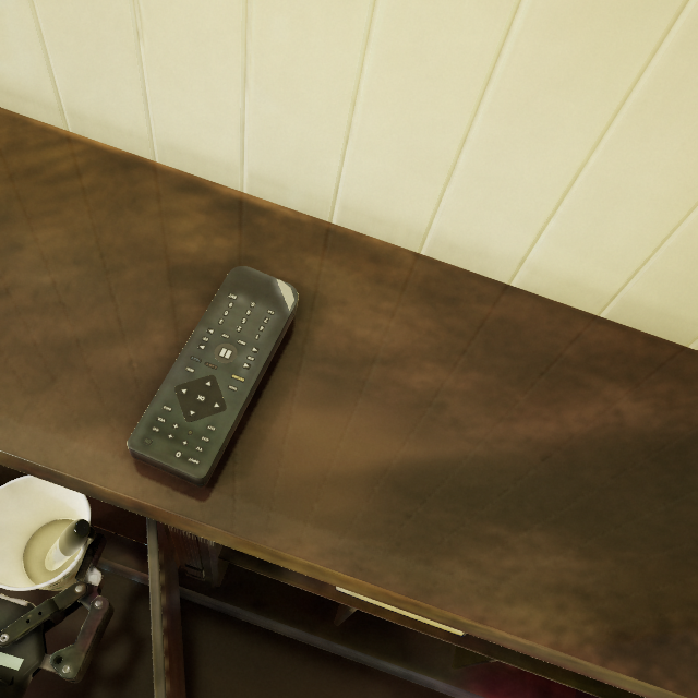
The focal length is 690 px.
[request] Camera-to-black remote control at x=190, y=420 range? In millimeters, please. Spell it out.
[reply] four hundred forty-nine millimetres
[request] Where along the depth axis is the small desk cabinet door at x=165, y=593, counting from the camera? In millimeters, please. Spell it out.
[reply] four hundred eighty-four millimetres
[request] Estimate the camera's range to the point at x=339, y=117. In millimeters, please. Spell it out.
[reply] five hundred eleven millimetres
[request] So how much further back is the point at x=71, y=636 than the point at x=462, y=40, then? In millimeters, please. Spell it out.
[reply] two hundred millimetres
